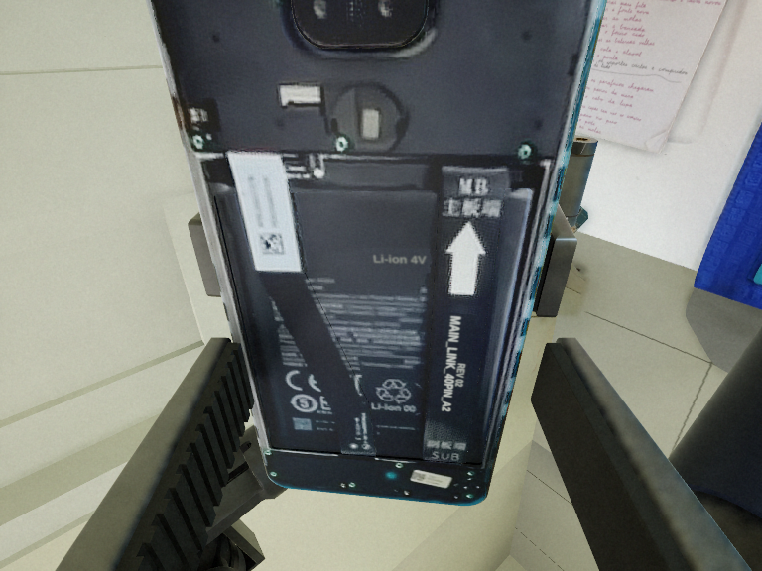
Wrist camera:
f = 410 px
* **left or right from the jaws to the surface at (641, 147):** Right.
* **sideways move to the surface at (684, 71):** Right 25.2 centimetres.
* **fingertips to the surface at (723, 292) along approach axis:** 22.9 centimetres.
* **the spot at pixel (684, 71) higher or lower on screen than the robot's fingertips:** Higher.
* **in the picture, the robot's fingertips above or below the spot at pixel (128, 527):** Above.
